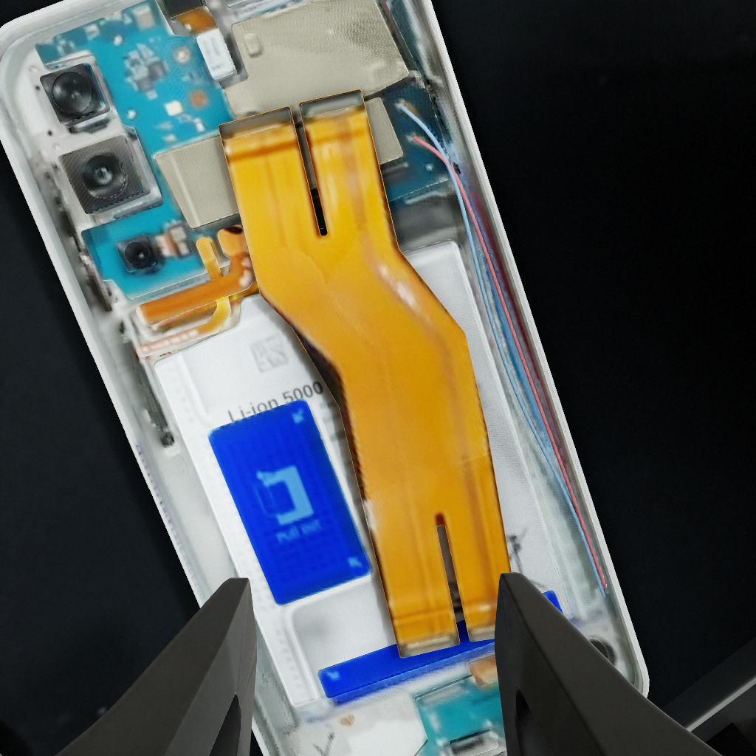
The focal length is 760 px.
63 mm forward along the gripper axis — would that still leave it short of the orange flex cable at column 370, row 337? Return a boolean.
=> False
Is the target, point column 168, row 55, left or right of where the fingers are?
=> To center on point column 168, row 55, the arm must translate left.
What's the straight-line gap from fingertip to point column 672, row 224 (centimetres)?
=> The separation between the fingertips and point column 672, row 224 measures 9.2 cm.
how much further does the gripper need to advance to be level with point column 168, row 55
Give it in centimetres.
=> For the fingertips to be even with point column 168, row 55, the arm must advance 6.4 cm.
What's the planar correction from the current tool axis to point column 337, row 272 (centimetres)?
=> The in-plane displacement from the gripper axis to point column 337, row 272 amounts to 0.6 cm to the left and 3.2 cm up.
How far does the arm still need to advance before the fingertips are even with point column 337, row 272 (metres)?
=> Only counting the approach direction, point column 337, row 272 is forward of the fingertip plane by 0.049 m.
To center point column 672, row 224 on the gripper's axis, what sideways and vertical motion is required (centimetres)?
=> In the gripper's frame, pointing the fingers straight at point column 672, row 224 calls for a shift of 5.8 cm to the right and 3.5 cm up.
